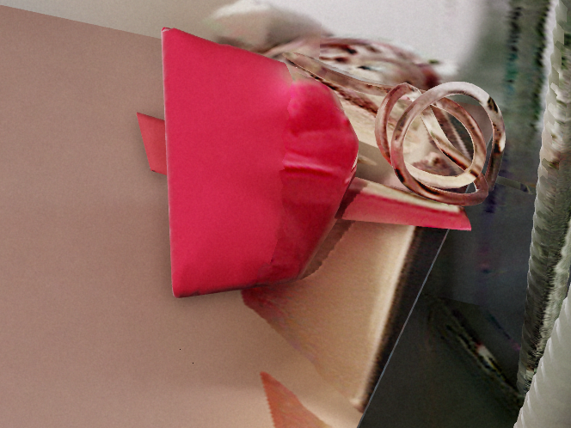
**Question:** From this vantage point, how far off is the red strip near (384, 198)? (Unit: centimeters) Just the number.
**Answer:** 87.7

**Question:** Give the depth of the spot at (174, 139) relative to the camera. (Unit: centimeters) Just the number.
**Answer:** 86.1

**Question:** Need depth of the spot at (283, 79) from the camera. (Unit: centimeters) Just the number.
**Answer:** 85.7

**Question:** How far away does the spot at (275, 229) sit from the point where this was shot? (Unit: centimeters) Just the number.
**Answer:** 84.4

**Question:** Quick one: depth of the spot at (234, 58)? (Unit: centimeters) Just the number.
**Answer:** 86.1

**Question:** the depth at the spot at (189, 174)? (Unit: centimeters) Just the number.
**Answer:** 85.0

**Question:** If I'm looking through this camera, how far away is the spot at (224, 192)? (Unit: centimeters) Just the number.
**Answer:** 84.3

